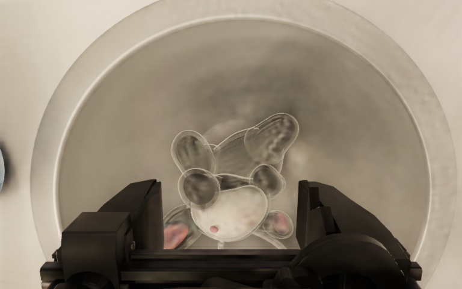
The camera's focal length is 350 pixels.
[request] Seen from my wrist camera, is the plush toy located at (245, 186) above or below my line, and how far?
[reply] 4 mm up relative to the gripper axis.
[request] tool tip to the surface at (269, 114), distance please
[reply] I estimate 62 mm.
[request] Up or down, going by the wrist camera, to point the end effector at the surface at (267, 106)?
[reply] Head up to aim at the surface at (267, 106).
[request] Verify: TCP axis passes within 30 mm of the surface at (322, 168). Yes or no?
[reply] no
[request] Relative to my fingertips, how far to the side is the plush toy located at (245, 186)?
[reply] Probably 6 mm right.
